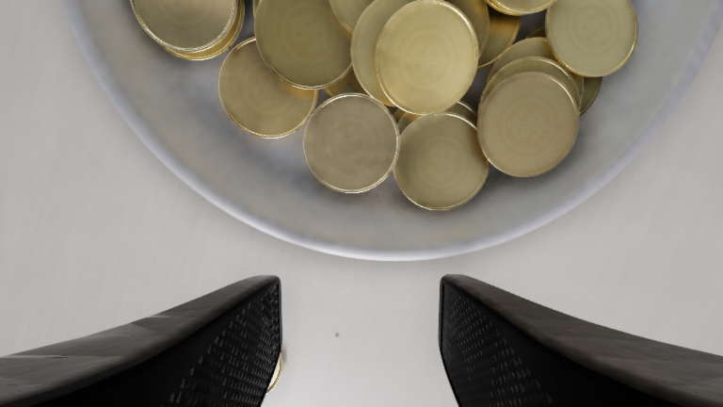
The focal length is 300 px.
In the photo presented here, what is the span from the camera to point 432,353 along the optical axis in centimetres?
12.2

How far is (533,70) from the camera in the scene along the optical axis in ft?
0.32

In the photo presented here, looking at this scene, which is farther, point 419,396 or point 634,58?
point 419,396

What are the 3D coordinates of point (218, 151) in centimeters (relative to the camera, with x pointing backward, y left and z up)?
(-10.2, 4.8, 1.8)

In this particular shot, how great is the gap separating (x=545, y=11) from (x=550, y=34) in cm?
1.3

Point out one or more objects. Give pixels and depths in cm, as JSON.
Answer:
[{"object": "gold coin", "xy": [522, 110], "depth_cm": 9.8}]

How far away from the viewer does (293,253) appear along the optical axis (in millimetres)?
115

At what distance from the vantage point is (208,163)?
9.7 centimetres

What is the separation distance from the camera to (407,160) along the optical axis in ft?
0.34

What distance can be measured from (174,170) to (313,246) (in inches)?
1.89

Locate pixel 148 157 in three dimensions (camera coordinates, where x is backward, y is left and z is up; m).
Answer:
(-0.109, 0.077, 0.017)

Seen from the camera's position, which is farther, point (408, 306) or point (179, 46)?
point (408, 306)

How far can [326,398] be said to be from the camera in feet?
0.40

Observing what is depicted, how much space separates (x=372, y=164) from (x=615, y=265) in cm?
10.6

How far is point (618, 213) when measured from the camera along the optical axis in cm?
11.6

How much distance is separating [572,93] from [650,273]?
0.268 feet

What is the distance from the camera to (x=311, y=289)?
4.60 inches

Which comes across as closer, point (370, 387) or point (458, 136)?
point (458, 136)
